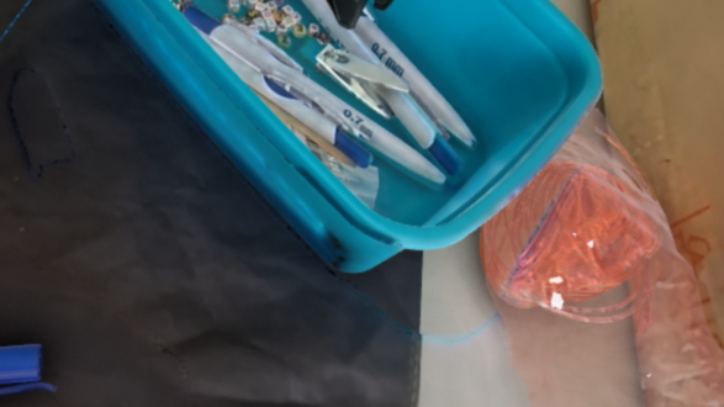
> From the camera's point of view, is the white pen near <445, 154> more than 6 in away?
yes
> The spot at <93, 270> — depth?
I'd say 9.0 in.
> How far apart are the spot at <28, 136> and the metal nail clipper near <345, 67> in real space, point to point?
approx 5.5 in
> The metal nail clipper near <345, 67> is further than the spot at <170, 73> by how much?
It's 1.7 in farther away.
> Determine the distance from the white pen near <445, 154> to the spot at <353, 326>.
approx 3.5 in
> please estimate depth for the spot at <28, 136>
About 9.5 in.
